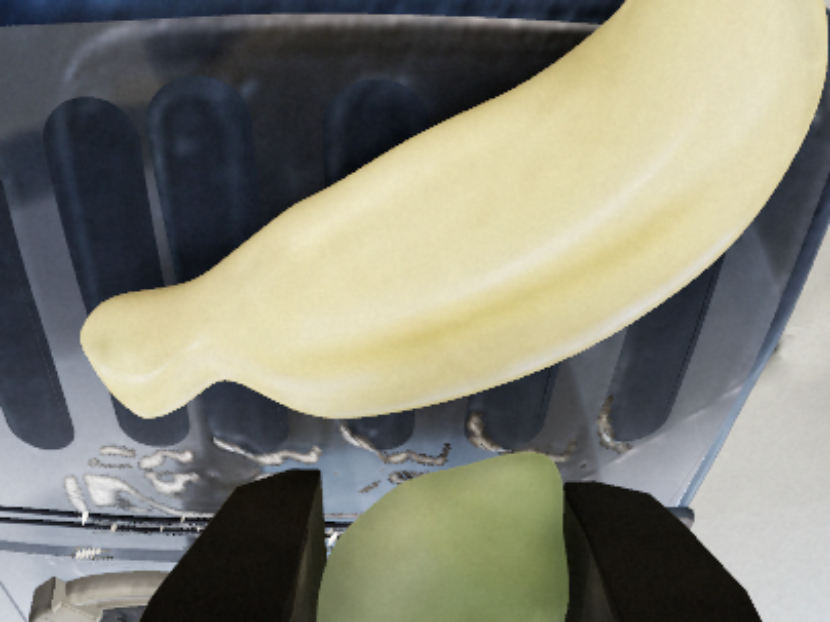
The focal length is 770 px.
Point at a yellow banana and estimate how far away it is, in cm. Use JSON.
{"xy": [416, 237], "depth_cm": 8.1}
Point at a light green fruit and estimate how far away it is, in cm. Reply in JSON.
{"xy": [401, 592], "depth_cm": 9.1}
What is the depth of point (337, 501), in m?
0.154
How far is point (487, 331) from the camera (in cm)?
8.2
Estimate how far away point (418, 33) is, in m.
0.090
